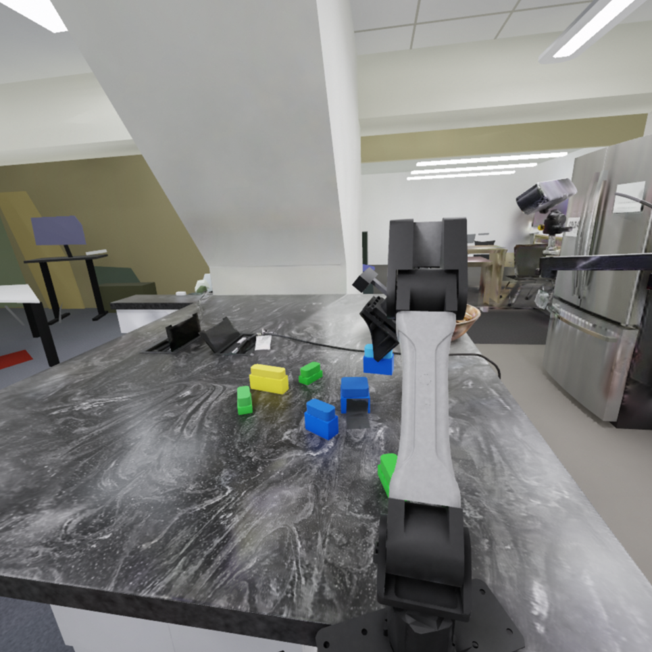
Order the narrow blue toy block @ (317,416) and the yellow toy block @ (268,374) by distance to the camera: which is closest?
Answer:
narrow blue toy block
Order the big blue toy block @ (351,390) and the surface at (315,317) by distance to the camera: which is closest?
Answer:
big blue toy block @ (351,390)
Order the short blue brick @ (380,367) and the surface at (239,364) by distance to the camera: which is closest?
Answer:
short blue brick @ (380,367)
